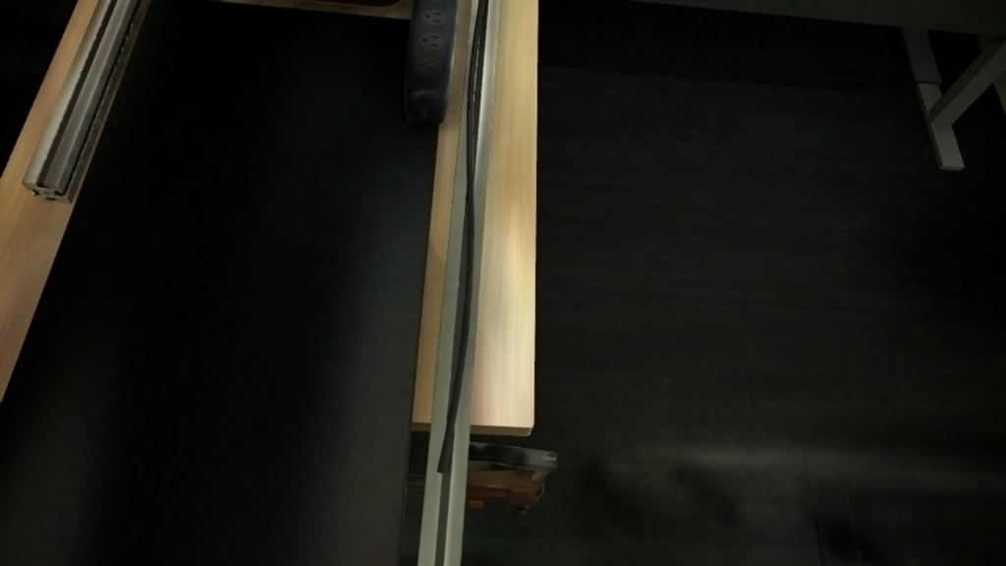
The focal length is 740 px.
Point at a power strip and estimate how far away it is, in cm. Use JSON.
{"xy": [424, 71], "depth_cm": 86.5}
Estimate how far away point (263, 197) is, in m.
0.84
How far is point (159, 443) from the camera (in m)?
0.70
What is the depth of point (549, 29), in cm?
205.5
